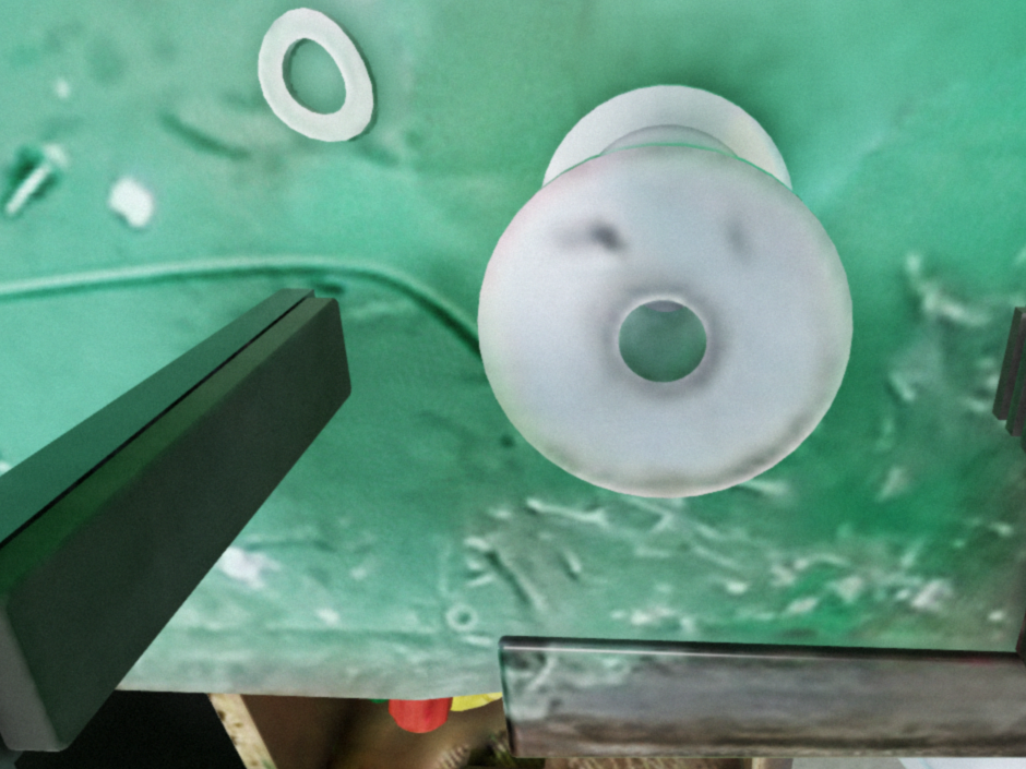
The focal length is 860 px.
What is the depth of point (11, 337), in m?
0.159
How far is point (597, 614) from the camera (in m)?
0.183
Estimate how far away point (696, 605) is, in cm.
18.1
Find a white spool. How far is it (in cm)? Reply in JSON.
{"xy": [703, 380], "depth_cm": 9.8}
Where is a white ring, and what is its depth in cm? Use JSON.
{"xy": [319, 23], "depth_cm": 12.9}
